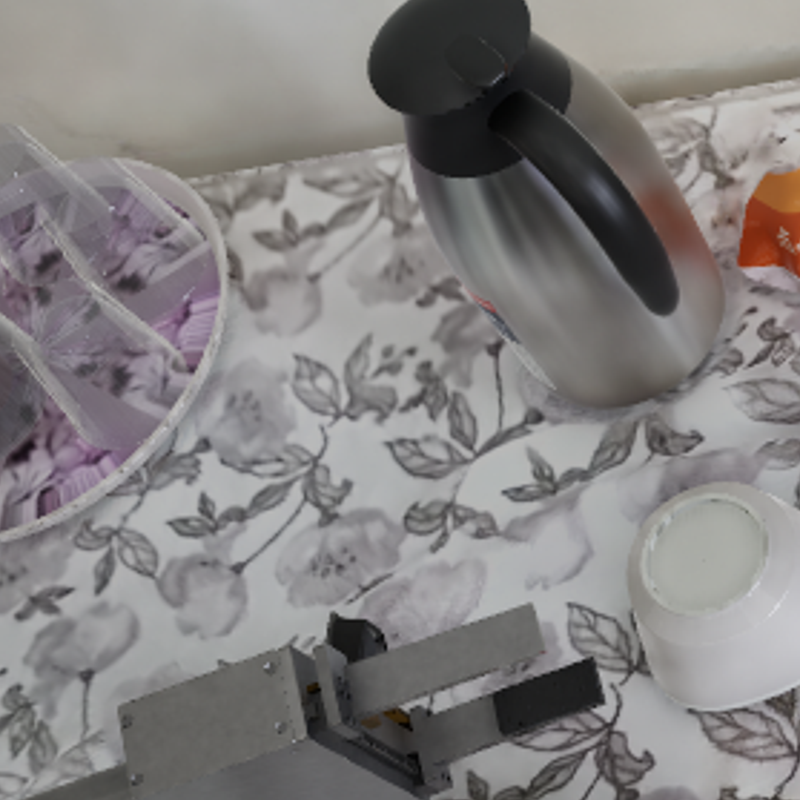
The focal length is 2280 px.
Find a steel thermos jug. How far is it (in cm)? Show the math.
Position in the image: (603, 313)
Endpoints: (479, 308), (673, 180)
Apparent size = sqrt((673 - 479)^2 + (308 - 180)^2) = 232 px
Physical size ≈ 12.6 cm
Distance from the camera = focal length * physical size / apparent size = 2280 * 12.6 / 232 = 123.8 cm
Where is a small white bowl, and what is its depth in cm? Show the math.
Position in the image: (703, 572)
Endpoints: (704, 485), (768, 698)
Apparent size = sqrt((768 - 704)^2 + (698 - 485)^2) = 222 px
Physical size ≈ 11.2 cm
Distance from the camera = focal length * physical size / apparent size = 2280 * 11.2 / 222 = 115.0 cm
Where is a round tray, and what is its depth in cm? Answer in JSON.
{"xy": [4, 503], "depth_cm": 140.2}
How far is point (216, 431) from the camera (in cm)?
138.7
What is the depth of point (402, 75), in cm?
112.9
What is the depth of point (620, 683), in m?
1.198
